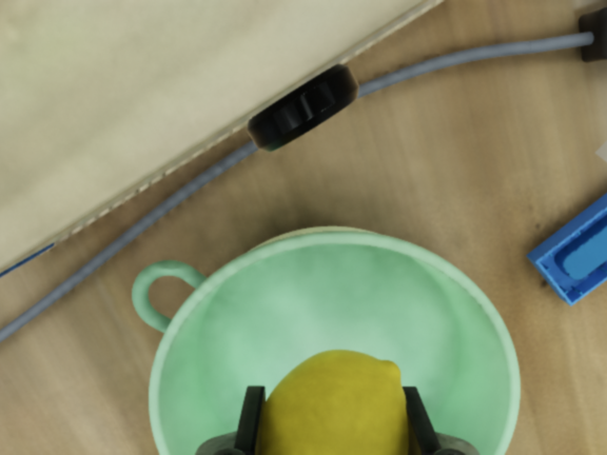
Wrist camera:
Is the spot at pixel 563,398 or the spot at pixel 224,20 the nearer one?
the spot at pixel 224,20

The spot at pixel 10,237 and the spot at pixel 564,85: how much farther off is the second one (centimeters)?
11.1 cm

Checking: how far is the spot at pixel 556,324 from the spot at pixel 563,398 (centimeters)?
4.7 cm

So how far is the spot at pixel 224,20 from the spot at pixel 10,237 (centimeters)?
6.6 cm

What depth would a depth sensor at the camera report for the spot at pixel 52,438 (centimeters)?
25.6 cm

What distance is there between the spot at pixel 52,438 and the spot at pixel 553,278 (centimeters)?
28.2 cm

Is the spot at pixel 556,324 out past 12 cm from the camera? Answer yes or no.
yes

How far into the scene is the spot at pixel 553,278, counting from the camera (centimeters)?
23.0 cm

